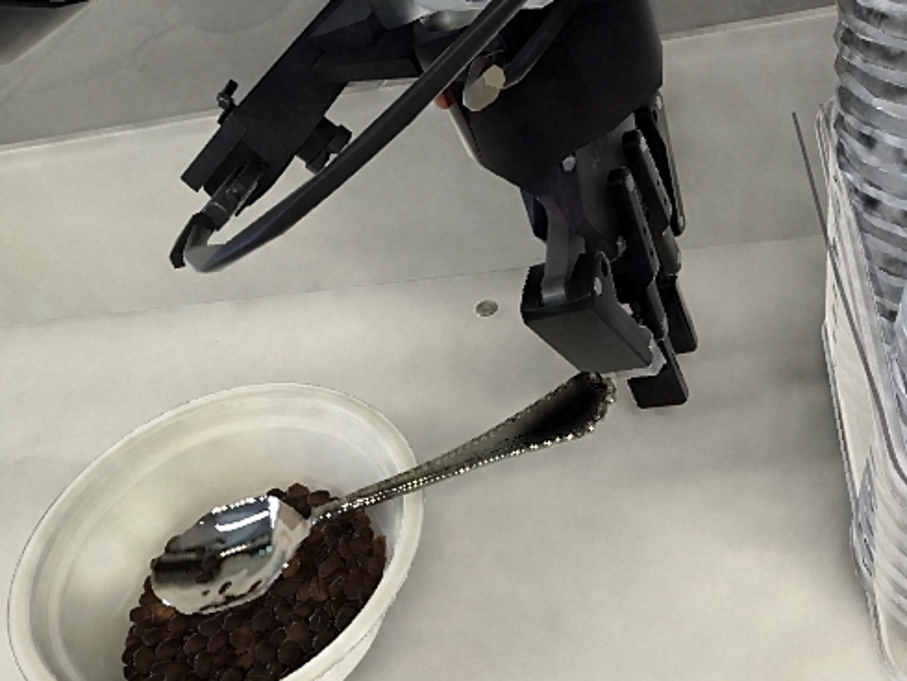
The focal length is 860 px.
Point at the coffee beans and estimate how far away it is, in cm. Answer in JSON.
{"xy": [150, 637], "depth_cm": 32.4}
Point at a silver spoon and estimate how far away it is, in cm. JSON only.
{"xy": [585, 398], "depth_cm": 27.3}
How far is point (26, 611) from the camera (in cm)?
30.9
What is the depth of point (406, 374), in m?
0.438
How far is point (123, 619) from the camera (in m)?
0.350
